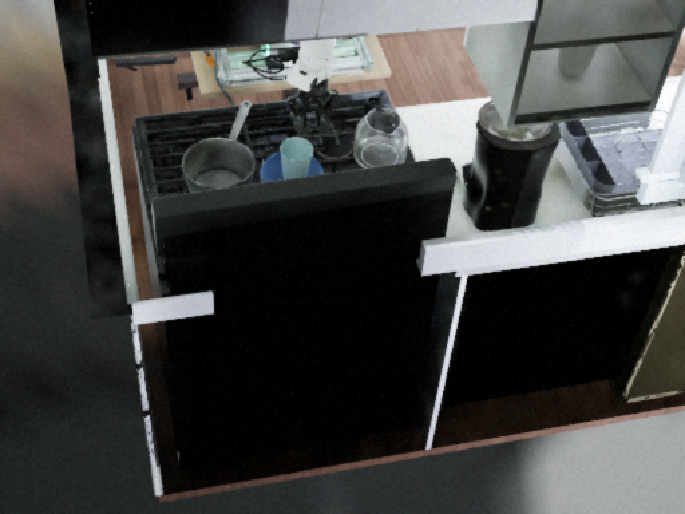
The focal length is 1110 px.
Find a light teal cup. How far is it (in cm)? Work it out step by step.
Pixel: (299, 154)
Endpoints: (281, 159), (312, 154)
Apparent size = √((312 − 281)² + (159 − 154)²) = 31 px
Actual size ≈ 8.3 cm
Depth = focal length × actual size / apparent size = 1110 × 8.3 / 31 = 297.2 cm
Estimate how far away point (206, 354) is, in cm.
304.6
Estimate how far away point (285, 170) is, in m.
2.907
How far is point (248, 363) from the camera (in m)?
3.125
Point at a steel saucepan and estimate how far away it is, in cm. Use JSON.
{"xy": [204, 157], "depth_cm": 300.6}
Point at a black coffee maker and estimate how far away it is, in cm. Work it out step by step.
Pixel: (522, 165)
Endpoints: (471, 162), (542, 184)
Apparent size = √((542 − 471)² + (184 − 162)²) = 74 px
Actual size ≈ 19.8 cm
Depth = focal length × actual size / apparent size = 1110 × 19.8 / 74 = 297.0 cm
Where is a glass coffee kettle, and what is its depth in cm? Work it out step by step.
Pixel: (373, 131)
Endpoints: (355, 131), (409, 138)
Apparent size = √((409 − 355)² + (138 − 131)²) = 54 px
Actual size ≈ 14.8 cm
Depth = focal length × actual size / apparent size = 1110 × 14.8 / 54 = 304.2 cm
